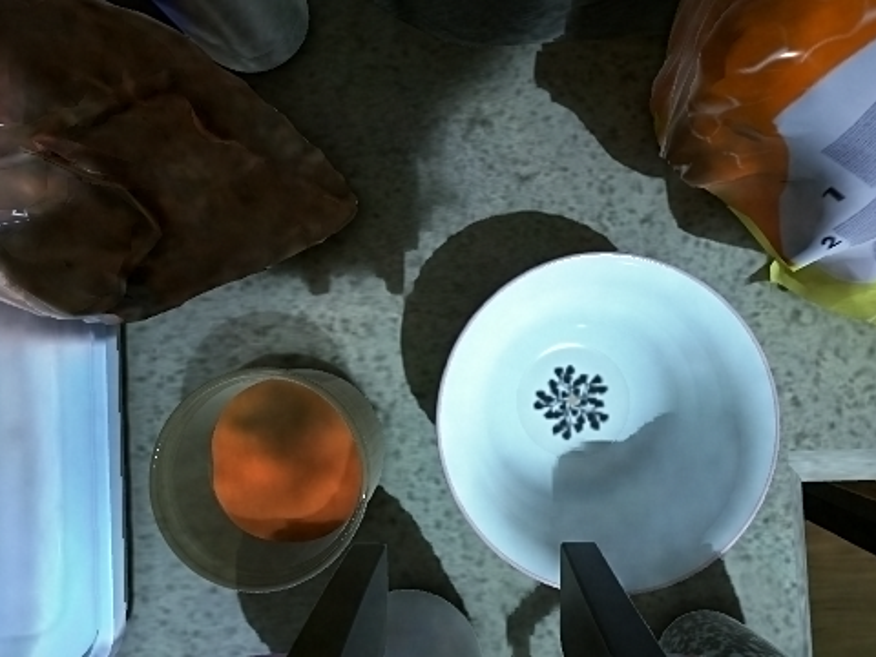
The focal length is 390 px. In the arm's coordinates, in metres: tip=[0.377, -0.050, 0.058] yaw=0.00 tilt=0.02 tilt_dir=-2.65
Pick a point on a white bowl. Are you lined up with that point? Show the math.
White bowl: pixel (583, 402)
Where the gripper would land: (474, 448)
Offset right in the picture ≈ 0.063 m
Offset up in the picture ≈ 0.017 m
Picture right, in the arm's axes = (cos(yaw), sin(yaw)) = (cos(0.00), sin(0.00)) = (1.000, 0.000)
Picture up, in the arm's axes = (-sin(yaw), cos(yaw)) = (0.000, 1.000)
Move = offset right · picture right + offset up · picture up = 0.063 · (1.000, 0.000) + 0.017 · (0.000, 1.000) = (0.063, 0.017) m
New position = tip + move = (0.377, -0.050) + (0.063, 0.017) = (0.440, -0.033) m
Distance to move = √(0.063² + 0.017²) = 0.065 m
Lined up (within 0.02 m)? 0.065 ≥ 0.02, so no
